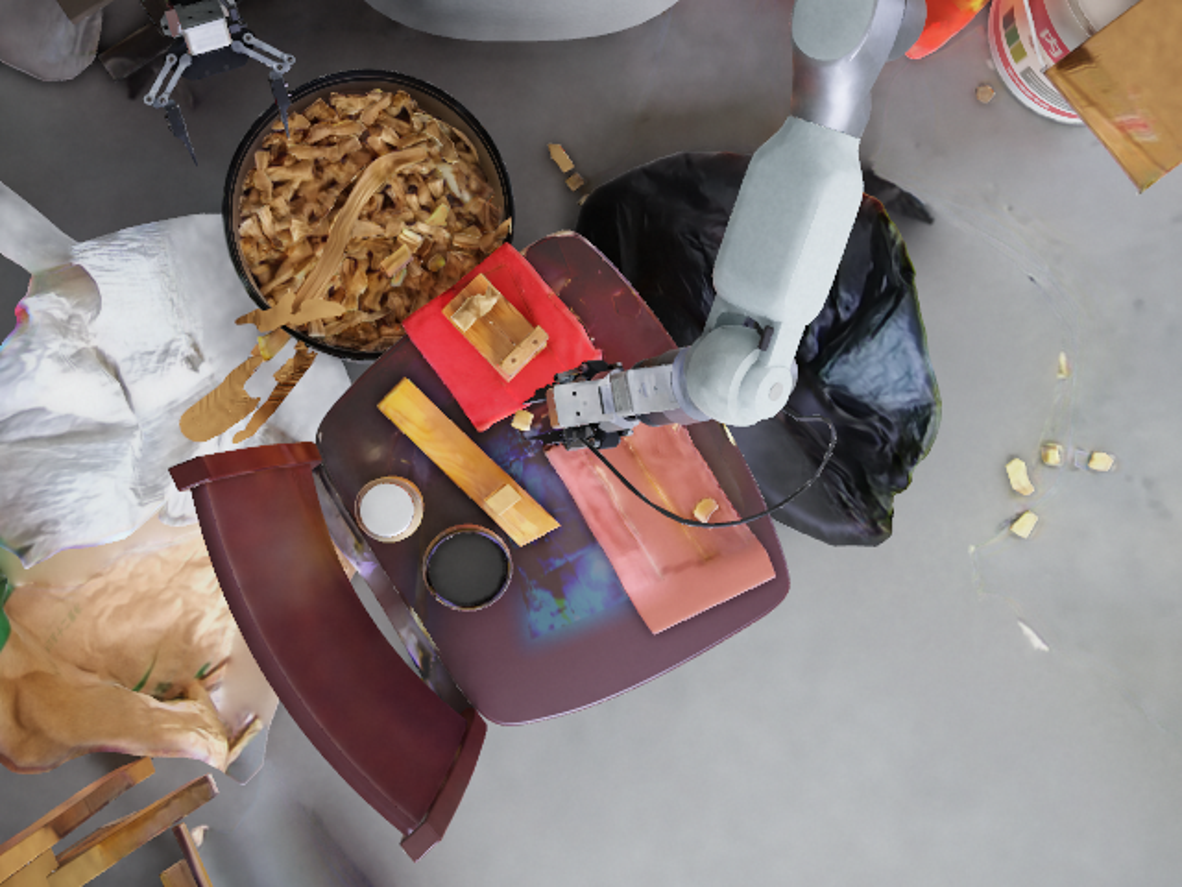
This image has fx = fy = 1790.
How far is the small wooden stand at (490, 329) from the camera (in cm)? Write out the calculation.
Real size ~ 6.1 cm
Edge pixels: (474, 346), (515, 307)
Apparent size = sqrt((515 - 474)**2 + (346 - 307)**2) = 57 px
Depth = focal length * real size / apparent size = 1790 * 6.1 / 57 = 191.6 cm
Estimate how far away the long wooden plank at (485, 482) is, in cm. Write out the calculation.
Real size ~ 22.5 cm
Edge pixels: (390, 391), (540, 535)
Apparent size = sqrt((540 - 390)**2 + (535 - 391)**2) = 208 px
Depth = focal length * real size / apparent size = 1790 * 22.5 / 208 = 193.6 cm
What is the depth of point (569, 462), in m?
1.967
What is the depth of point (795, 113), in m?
1.650
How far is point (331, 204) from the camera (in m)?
2.024
